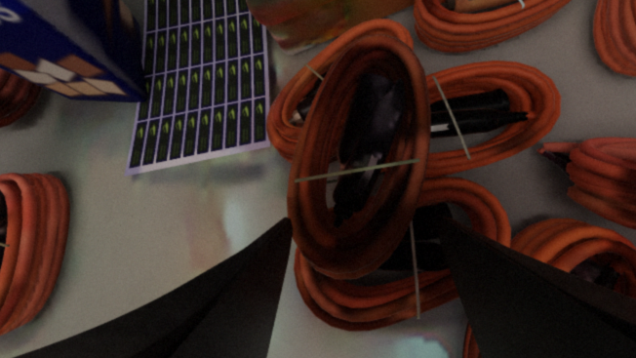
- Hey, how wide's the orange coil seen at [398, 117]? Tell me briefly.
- About 7.5 centimeters, judging by the image.
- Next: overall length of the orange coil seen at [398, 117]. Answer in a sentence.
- I'd guess 14.0 centimeters.
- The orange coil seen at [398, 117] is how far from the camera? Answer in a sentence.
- The camera is 14.6 centimeters from the orange coil seen at [398, 117].
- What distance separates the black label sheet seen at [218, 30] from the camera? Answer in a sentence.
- Its depth is about 26.4 centimeters.
